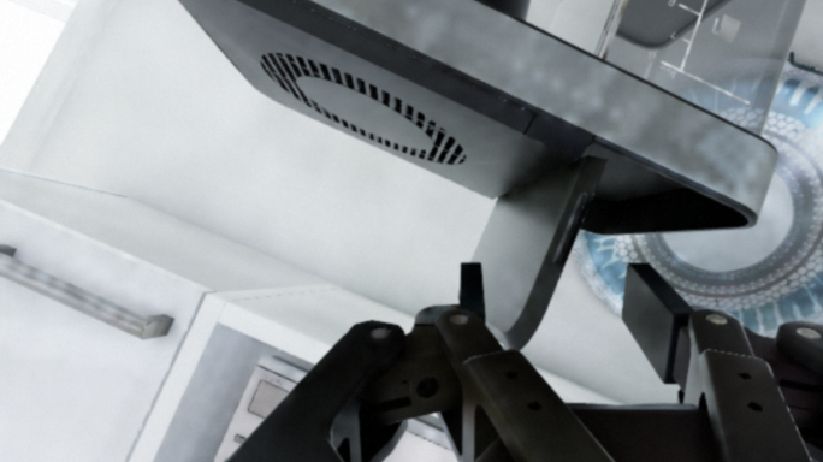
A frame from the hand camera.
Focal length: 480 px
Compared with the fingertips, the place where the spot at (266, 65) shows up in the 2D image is higher.
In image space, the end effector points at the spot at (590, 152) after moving up.
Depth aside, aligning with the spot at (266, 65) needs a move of 12.7 cm to the left and 7.3 cm up.
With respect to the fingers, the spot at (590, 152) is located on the right.
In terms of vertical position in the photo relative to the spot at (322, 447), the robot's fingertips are further up.
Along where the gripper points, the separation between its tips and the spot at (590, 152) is 11.6 cm.
